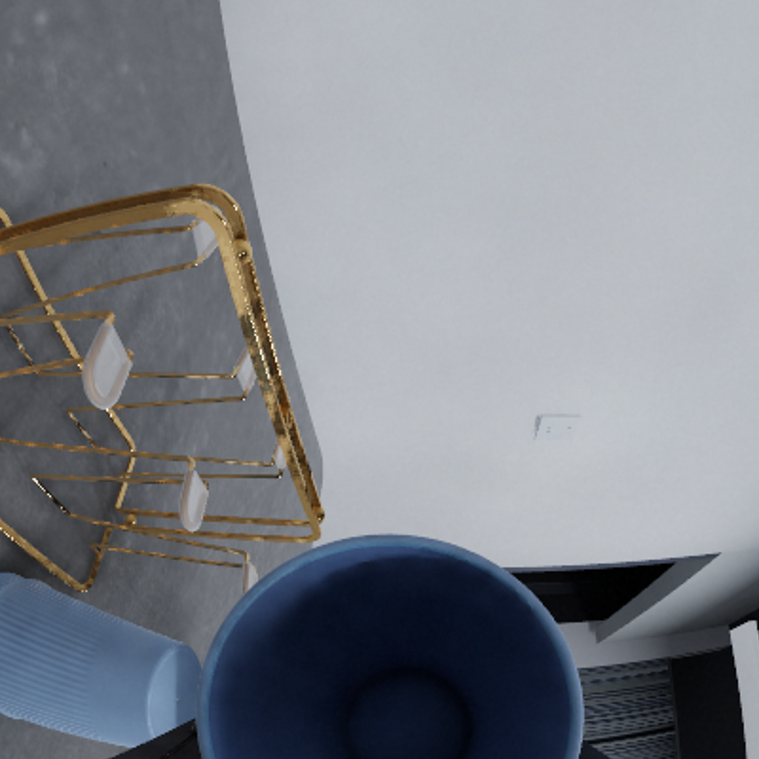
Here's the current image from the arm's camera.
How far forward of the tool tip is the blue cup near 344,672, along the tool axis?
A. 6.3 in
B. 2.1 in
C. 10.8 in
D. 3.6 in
B.

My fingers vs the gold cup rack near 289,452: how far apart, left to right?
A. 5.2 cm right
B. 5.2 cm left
B.

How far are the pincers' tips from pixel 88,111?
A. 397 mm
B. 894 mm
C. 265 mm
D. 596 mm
A.

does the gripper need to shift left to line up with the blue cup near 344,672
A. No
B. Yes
B.

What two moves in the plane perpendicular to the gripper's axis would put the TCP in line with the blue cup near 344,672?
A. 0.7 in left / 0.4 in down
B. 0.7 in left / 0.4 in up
A.

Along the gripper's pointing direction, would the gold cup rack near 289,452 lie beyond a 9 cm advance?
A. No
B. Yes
B.

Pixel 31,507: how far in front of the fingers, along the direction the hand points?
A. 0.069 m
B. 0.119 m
B.

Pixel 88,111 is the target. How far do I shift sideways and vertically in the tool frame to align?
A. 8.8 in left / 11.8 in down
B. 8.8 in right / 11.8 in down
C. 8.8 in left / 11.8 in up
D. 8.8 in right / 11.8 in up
C.

